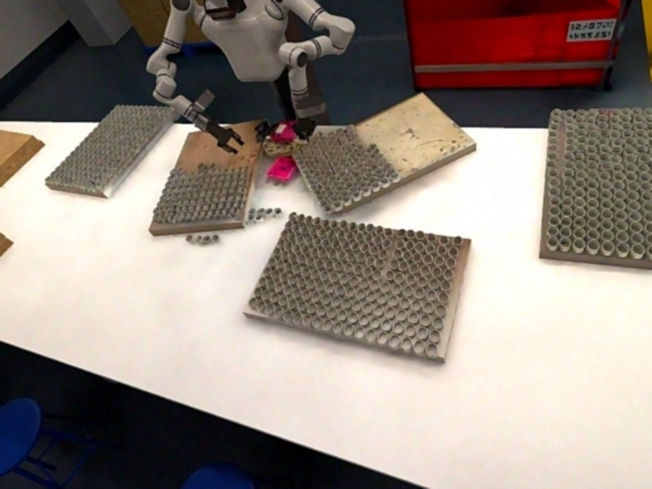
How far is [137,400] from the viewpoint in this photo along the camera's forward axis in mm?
2189

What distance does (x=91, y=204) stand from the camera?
1933 millimetres

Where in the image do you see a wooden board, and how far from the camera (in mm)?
(417,147), 1535 mm

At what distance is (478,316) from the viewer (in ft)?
3.76

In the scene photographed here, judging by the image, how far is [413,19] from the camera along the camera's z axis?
2648mm

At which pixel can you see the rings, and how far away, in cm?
(358,266), 128.4 cm

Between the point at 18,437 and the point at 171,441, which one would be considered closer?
the point at 18,437

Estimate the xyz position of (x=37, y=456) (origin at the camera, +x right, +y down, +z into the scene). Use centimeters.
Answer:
(-145.0, 106.6, 215.2)

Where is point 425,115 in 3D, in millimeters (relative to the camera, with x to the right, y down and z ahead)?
(379, -492, 1625)

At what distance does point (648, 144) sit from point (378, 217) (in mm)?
817

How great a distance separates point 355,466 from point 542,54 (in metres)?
2.48

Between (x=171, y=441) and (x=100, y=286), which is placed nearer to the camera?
(x=100, y=286)

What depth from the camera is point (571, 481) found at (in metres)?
0.89

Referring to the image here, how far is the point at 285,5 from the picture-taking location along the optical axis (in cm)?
146.3

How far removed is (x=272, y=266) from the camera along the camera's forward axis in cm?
137.1

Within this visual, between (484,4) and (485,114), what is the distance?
0.62 metres

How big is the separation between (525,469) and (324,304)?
2.025 ft

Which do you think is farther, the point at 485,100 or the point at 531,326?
the point at 485,100

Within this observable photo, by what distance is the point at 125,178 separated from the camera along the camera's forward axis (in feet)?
6.47
